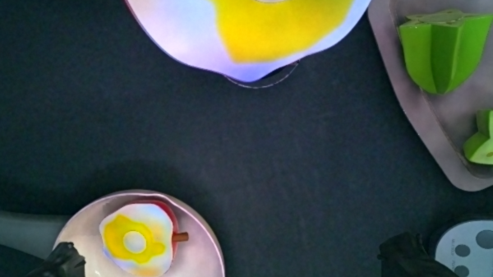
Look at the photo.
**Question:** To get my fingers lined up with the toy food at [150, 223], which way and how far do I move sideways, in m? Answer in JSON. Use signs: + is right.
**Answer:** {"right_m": -0.052}

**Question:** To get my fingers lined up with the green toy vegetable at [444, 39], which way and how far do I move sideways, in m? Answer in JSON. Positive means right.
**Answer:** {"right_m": 0.118}

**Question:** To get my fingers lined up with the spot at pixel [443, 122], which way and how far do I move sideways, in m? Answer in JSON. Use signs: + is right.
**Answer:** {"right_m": 0.139}

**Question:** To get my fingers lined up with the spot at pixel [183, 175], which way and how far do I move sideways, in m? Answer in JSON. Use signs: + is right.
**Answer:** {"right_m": -0.033}

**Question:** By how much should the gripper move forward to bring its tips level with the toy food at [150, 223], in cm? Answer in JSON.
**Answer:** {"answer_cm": 13.5}

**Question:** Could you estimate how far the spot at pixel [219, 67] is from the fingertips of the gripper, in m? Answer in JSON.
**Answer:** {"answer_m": 0.041}

